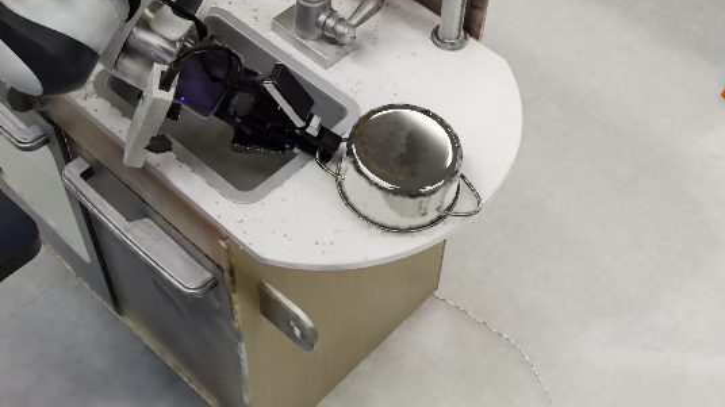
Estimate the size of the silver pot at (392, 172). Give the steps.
Physical size: about 13.4 cm
Edge pixels: (338, 193), (462, 147)
Size in pixels = sqrt((462 - 338)^2 + (193 - 147)^2) = 132 px
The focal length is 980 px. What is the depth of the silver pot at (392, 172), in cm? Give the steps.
Distance from the camera = focal length * physical size / size in pixels = 980 * 13.4 / 132 = 99.5 cm
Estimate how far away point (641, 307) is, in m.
1.617
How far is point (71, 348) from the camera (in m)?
1.486
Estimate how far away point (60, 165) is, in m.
1.227
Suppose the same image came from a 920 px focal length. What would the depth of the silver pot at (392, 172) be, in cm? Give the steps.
Distance from the camera = focal length * physical size / size in pixels = 920 * 13.4 / 132 = 93.4 cm
